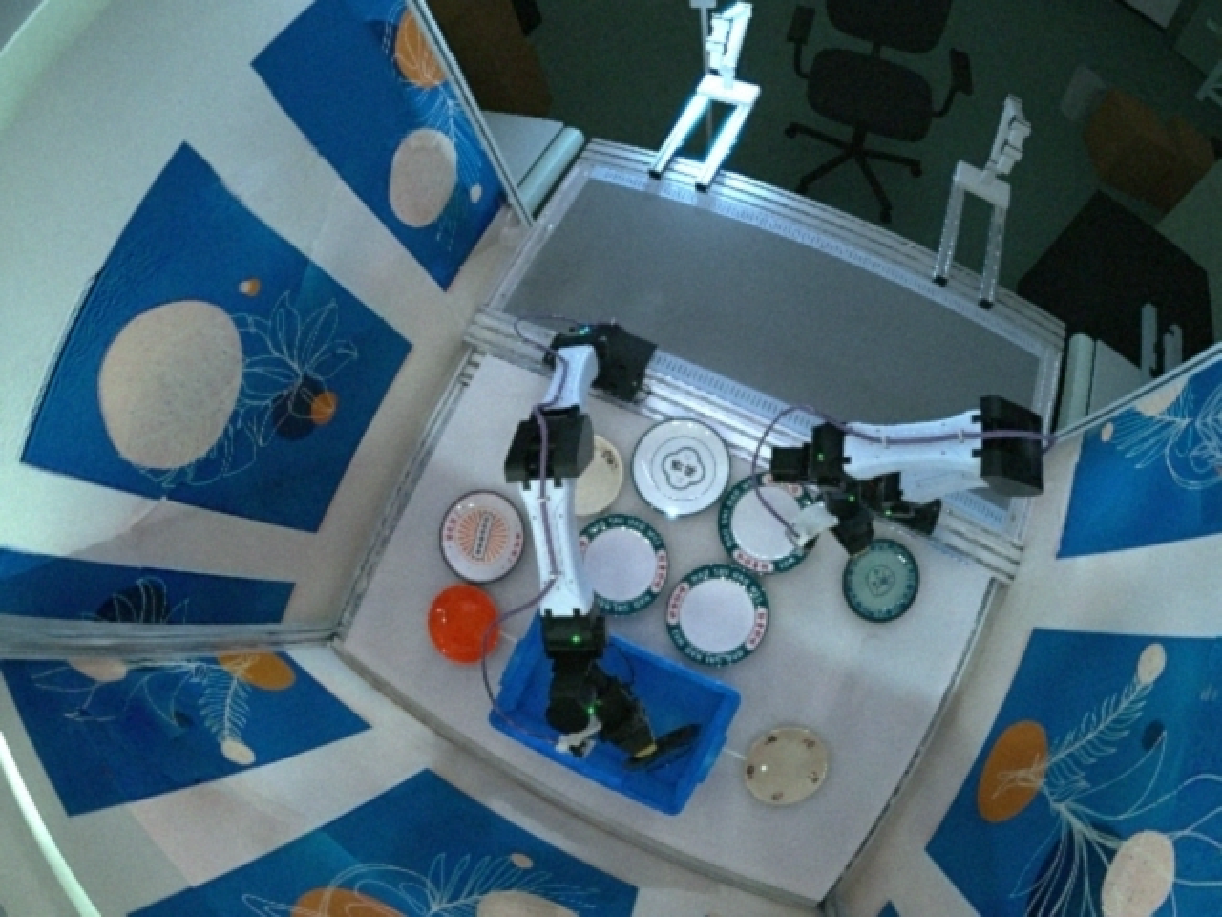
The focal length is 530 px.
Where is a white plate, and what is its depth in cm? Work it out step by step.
Pixel: (688, 472)
Endpoints: (658, 422), (703, 511)
Span in the image = sqrt((703 - 658)^2 + (511 - 422)^2) = 100 px
Real span ≈ 18.2 cm
Depth = focal length * real span / span in the image = 530 * 18.2 / 100 = 96.5 cm
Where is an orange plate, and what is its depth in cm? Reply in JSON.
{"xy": [464, 627], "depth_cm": 95.2}
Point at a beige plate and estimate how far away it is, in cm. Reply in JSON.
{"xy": [781, 753], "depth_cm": 80.5}
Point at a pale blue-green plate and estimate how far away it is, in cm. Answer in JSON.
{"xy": [865, 577], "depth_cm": 85.1}
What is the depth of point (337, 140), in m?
0.589
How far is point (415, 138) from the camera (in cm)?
71.7
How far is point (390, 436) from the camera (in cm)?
102.8
